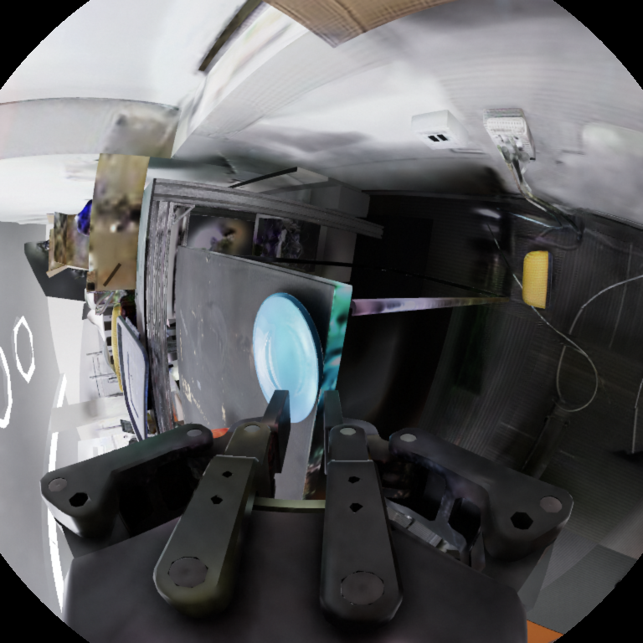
* **the blue plate at <277, 366> L-R distance from jaws:** left: 1.2 in
* **the surface at <262, 300> horizontal side vs hand:** left
* **left-right and up-down from the gripper axis to the surface at <208, 280>:** left: 6.2 in; up: 2.8 in
